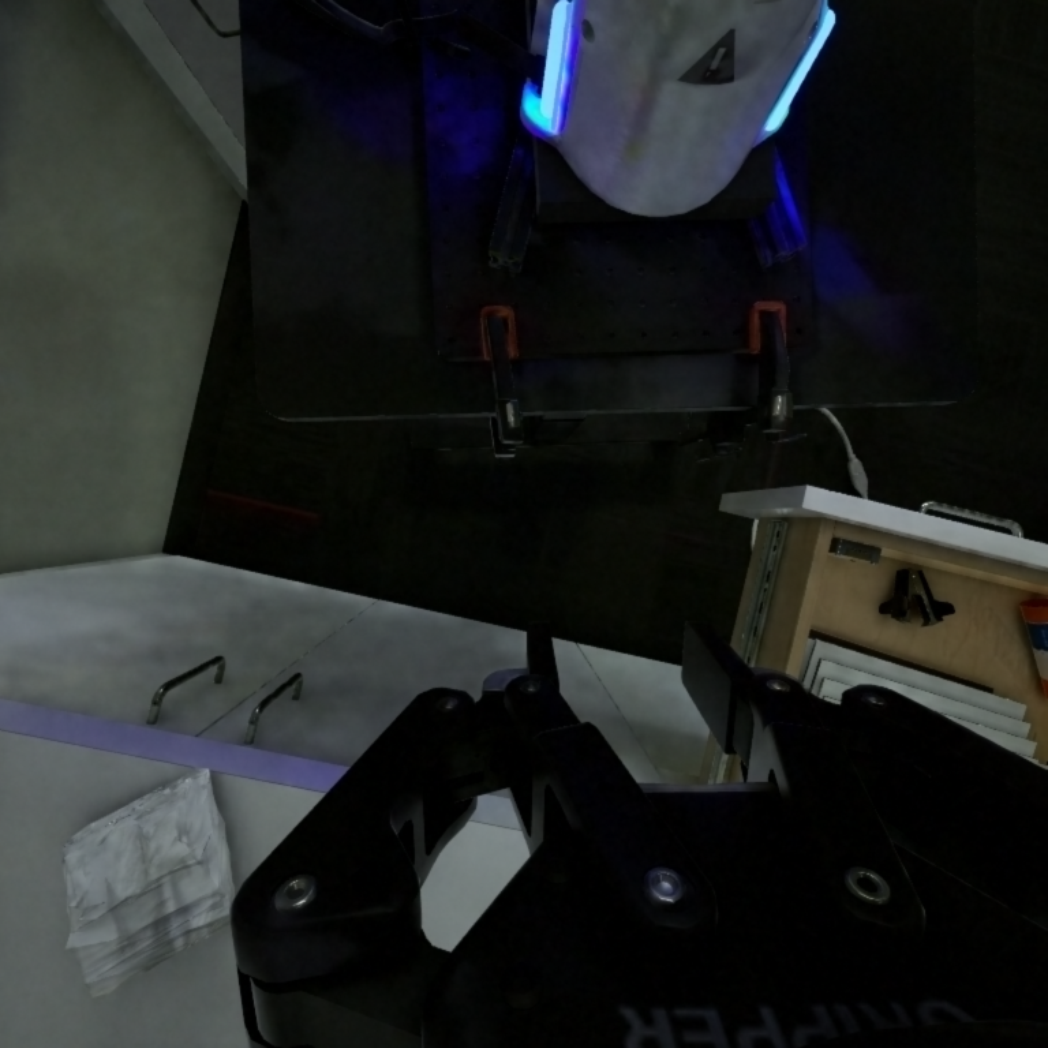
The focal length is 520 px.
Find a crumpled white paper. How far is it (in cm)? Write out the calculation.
Position in the image: (134, 893)
Opposite edges: (111, 813), (186, 948)
Size in the image = √((186 - 111)² + (948 - 813)²) = 154 px
Actual size ≈ 9.0 cm
Distance from the camera = focal length × actual size / size in the image = 520 × 9.0 / 154 = 30.4 cm
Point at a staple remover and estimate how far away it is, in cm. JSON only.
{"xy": [904, 591], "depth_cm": 51.1}
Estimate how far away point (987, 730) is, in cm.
51.7
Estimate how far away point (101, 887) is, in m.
0.292
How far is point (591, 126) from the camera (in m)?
0.328
